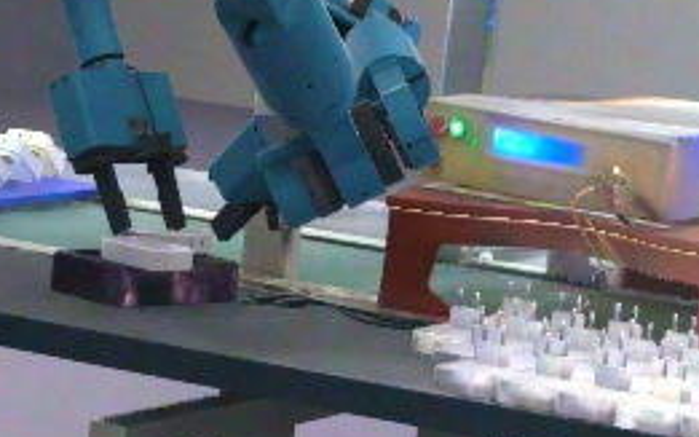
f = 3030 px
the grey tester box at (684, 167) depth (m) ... 3.04
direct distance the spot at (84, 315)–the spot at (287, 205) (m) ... 0.38
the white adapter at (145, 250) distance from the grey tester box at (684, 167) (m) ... 0.54
